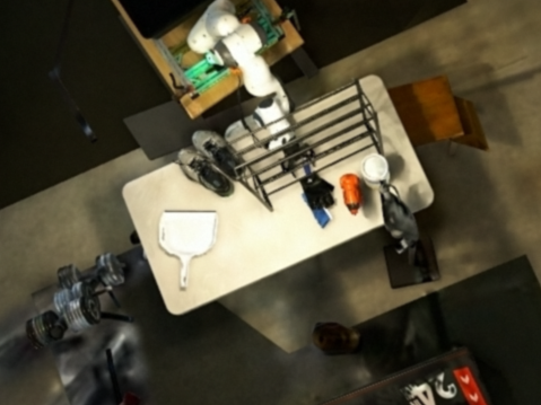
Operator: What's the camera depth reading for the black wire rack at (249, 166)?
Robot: around 3.8 m
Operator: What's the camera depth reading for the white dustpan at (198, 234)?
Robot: around 4.0 m
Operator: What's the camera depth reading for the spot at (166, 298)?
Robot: around 4.0 m
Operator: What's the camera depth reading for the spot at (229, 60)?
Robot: around 3.6 m
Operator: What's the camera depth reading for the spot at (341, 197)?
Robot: around 3.9 m
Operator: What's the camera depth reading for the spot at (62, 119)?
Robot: around 5.1 m
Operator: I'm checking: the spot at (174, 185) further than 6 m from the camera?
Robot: nope
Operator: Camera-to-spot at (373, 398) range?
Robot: around 4.1 m
